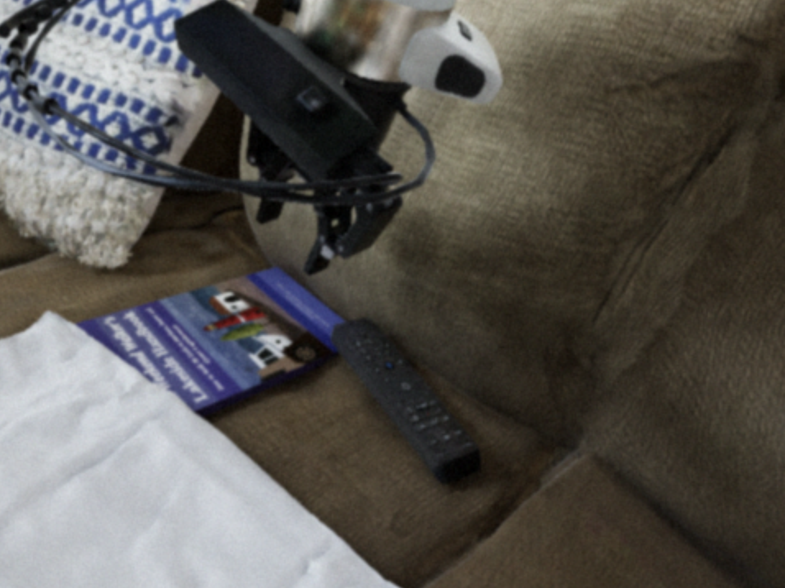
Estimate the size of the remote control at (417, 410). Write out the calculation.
Physical size ≈ 18.1 cm
Opposite edges: (348, 320), (467, 475)
Size in pixels = √((467 - 348)² + (475 - 320)²) = 195 px
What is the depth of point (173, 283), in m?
0.654
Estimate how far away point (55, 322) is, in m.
0.525
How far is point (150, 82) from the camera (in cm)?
64.8
